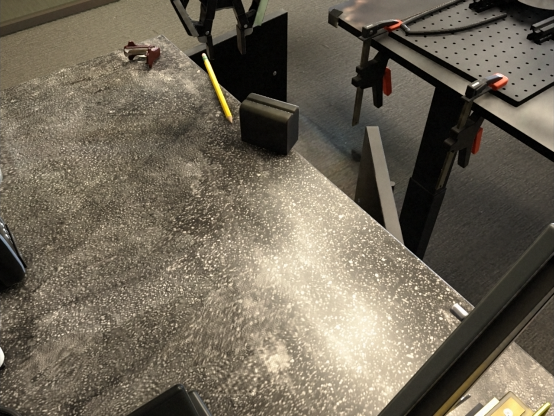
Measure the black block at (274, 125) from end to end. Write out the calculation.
True size ~ 8.3 cm
Endpoints: (239, 115), (298, 132)
Apparent size = sqrt((298 - 239)**2 + (132 - 115)**2) = 61 px
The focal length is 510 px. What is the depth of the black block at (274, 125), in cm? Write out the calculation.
Distance from the camera = focal length * true size / apparent size = 510 * 8.3 / 61 = 69.4 cm
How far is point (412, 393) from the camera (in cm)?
23.0
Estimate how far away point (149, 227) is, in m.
0.605
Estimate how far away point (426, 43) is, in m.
0.994
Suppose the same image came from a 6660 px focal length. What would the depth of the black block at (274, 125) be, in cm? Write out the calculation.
Distance from the camera = focal length * true size / apparent size = 6660 * 8.3 / 61 = 906.2 cm
